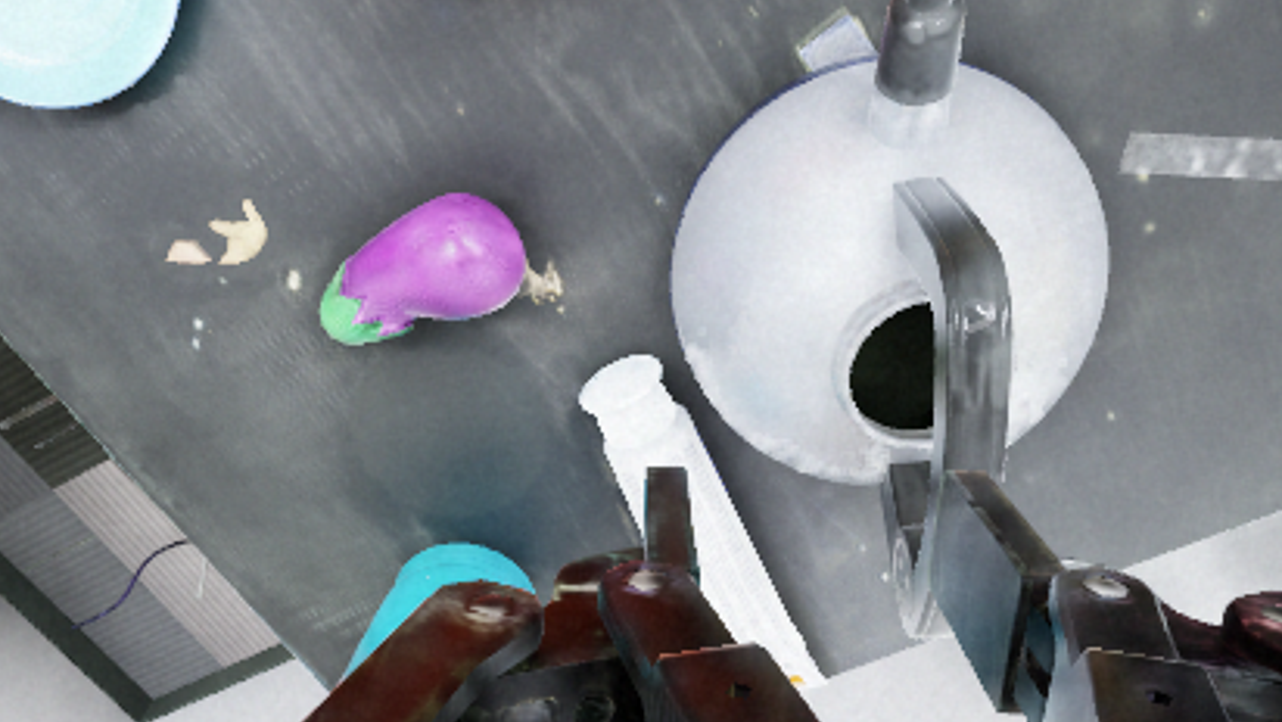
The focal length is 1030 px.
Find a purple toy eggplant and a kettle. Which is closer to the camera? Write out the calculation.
Purple toy eggplant: pixel (368, 297), depth ≈ 34.4 cm
Kettle: pixel (869, 312), depth ≈ 27.8 cm
Comparison: 27.8 < 34.4
Answer: kettle
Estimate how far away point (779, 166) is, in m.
0.29
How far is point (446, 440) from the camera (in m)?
0.41
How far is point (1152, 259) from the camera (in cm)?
36.2
